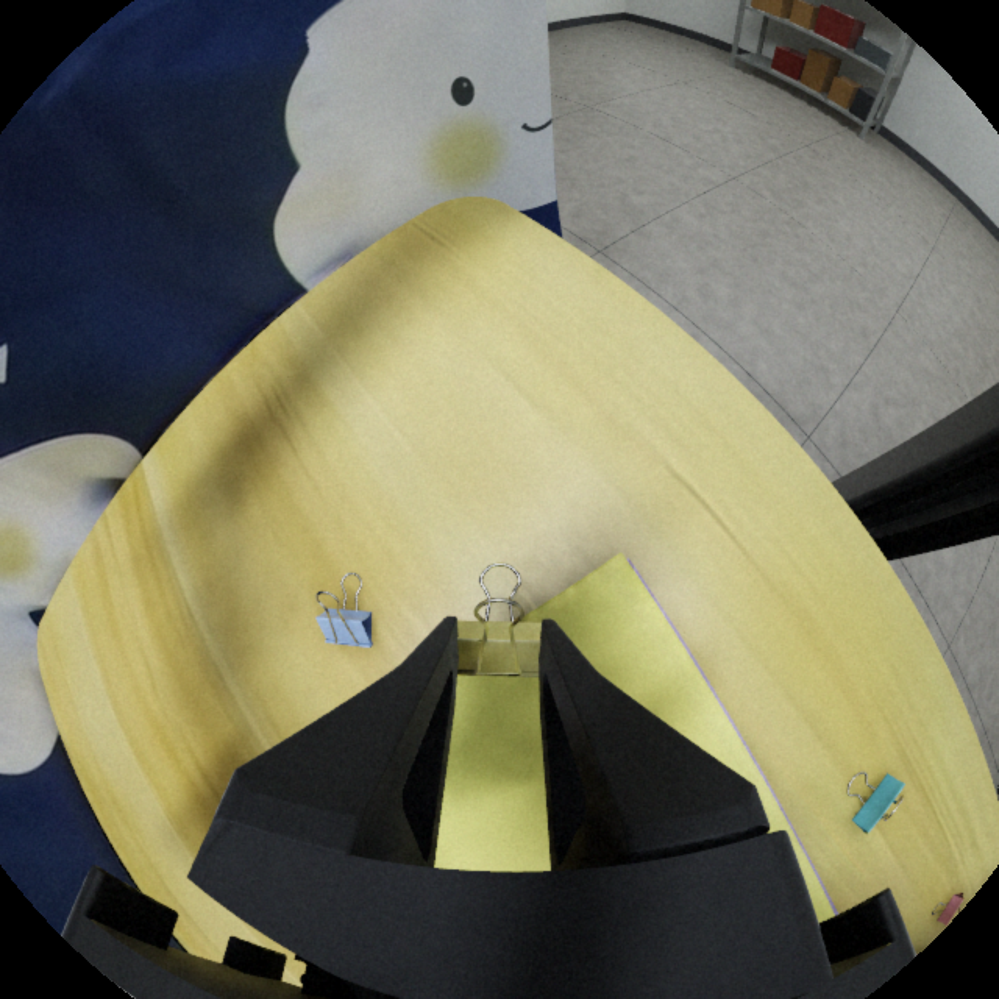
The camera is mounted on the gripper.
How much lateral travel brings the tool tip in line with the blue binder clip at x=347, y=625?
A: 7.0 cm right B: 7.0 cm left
B
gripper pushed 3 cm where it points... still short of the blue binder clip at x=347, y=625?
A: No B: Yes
B
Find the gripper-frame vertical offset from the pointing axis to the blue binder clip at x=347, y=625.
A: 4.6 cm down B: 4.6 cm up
A
